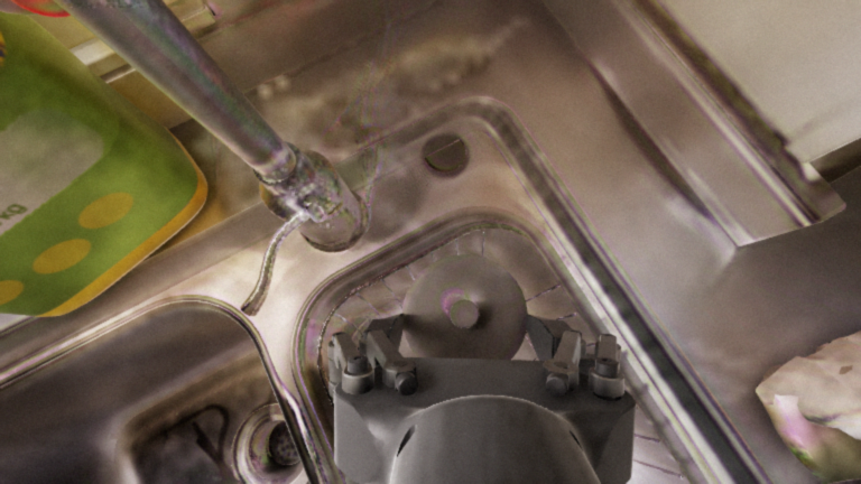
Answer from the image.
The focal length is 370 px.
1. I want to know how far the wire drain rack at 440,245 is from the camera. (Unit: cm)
28.2
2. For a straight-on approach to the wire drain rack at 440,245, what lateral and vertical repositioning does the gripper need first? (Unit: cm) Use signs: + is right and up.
[-1.6, +3.9]
